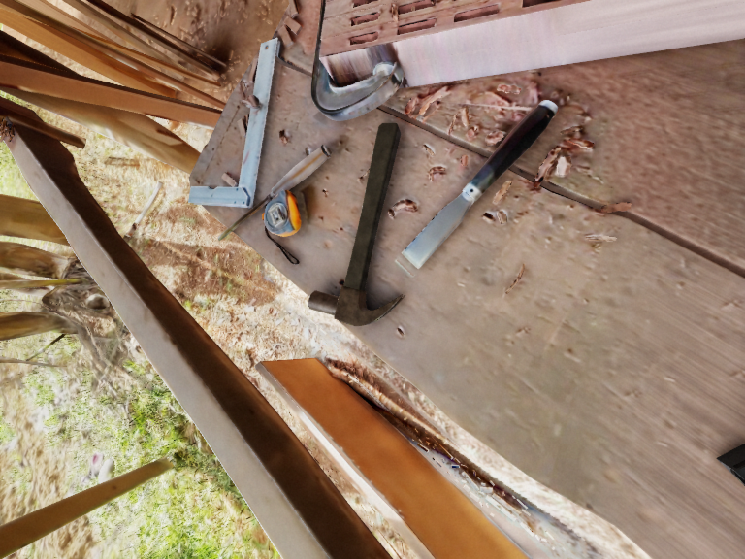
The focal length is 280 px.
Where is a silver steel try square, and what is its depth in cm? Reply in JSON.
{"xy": [237, 198], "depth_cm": 49.1}
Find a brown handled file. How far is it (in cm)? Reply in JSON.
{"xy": [317, 155], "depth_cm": 42.8}
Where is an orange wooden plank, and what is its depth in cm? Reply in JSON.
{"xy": [318, 404], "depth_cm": 91.6}
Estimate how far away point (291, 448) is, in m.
0.365
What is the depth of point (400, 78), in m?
0.371
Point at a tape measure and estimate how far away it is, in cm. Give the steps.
Position in the image: (283, 208)
Edges: (265, 227), (300, 227)
Size in pixels = 300 - 265 = 35 px
True size: about 5.4 cm
Distance from the camera = focal length * true size / size in pixels = 280 * 5.4 / 35 = 43.2 cm
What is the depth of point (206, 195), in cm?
52.0
